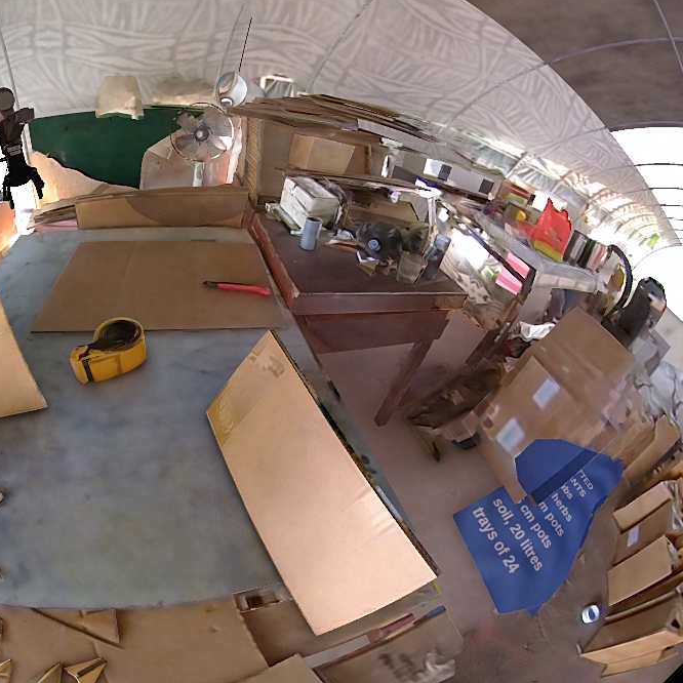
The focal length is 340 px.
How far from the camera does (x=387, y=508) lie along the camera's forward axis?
0.35 meters

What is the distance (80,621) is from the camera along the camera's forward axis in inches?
9.42

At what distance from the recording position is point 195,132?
1.65 meters

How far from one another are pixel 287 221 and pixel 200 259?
37.9cm

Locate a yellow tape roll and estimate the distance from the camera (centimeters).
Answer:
(96,358), 52.9 centimeters

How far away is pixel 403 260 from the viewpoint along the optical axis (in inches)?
40.81

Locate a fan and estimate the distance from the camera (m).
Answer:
[201,131], 1.638 m

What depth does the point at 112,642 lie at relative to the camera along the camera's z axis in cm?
24.2

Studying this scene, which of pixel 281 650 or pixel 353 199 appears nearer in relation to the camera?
pixel 281 650

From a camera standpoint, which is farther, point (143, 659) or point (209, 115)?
point (209, 115)

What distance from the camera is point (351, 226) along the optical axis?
3.901 ft

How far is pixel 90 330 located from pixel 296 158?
93.4cm

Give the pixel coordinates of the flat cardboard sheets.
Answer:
(198, 660)

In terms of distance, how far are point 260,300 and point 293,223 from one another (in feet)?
1.46

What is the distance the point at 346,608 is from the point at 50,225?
2495 millimetres

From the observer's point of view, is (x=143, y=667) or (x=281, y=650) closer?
(x=143, y=667)

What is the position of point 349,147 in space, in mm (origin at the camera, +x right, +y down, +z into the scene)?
(38, -751, 1178)

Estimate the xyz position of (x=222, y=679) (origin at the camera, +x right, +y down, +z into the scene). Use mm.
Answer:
(-139, 432, 262)

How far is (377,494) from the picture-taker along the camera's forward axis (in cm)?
36.3

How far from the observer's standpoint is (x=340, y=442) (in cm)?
40.8

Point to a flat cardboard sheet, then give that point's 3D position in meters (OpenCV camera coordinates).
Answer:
(72,303), at (-0.683, -0.089, 0.676)
